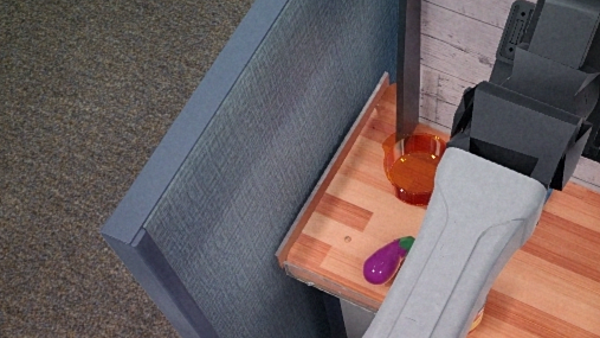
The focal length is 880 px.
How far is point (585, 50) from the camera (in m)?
0.55
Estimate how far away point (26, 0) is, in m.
1.90
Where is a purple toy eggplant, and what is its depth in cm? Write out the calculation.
Position in the image: (386, 257)
Edges: (366, 280), (411, 236)
Size in the image = √((411 - 366)² + (280 - 236)²) = 63 px
True size ≈ 7.4 cm
Distance = focal length · true size / size in the image = 880 · 7.4 / 63 = 103.4 cm
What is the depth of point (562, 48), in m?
0.56
